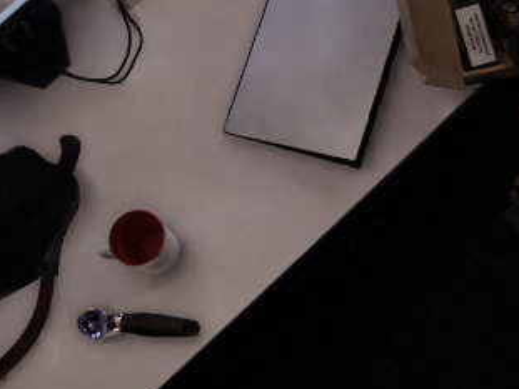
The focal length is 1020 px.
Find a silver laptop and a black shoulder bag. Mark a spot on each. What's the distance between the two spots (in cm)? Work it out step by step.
Silver laptop: at (326, 35), depth: about 161.4 cm
Black shoulder bag: at (17, 231), depth: about 158.6 cm
Gap across the image: about 56.7 cm
Depth gap = 161.4 - 158.6 = 2.8 cm
Total distance = sqrt(gap across the image^2 + depth gap^2) = sqrt(56.7^2 + 2.8^2) = 56.8 cm
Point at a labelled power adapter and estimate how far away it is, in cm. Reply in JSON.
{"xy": [478, 27], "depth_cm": 159.8}
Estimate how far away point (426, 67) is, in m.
1.455
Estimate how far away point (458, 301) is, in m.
2.258
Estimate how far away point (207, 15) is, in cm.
169.1
